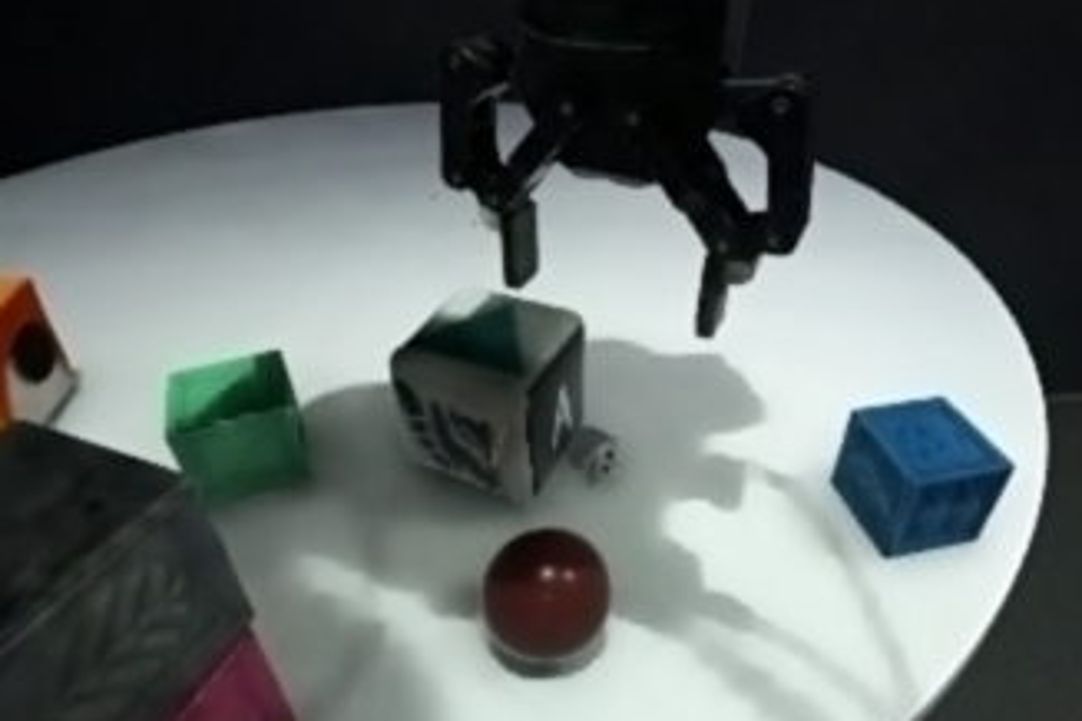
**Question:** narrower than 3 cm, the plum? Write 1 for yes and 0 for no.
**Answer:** 0

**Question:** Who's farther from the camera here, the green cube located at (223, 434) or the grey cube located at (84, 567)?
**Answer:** the green cube

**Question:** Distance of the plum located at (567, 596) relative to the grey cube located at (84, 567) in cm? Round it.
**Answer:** 16 cm

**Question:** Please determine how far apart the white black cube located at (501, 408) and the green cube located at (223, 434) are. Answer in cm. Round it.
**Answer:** 14 cm

